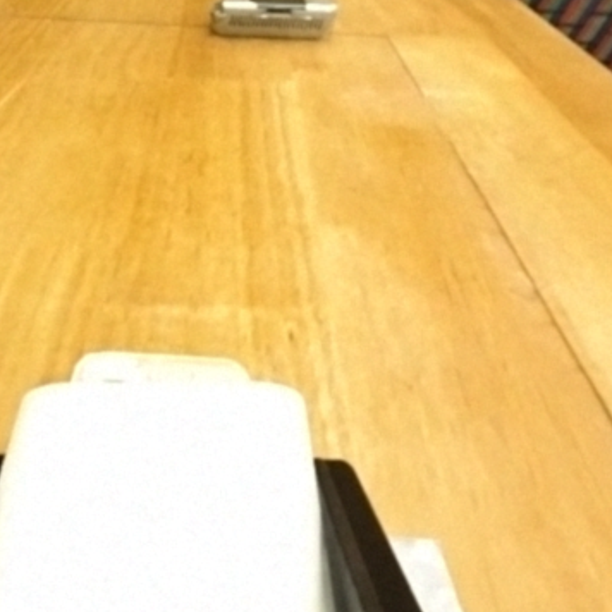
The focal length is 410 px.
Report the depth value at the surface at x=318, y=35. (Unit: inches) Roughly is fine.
10in.
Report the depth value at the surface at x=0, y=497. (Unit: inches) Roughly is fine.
2in.
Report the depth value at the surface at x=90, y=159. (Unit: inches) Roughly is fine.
6in.
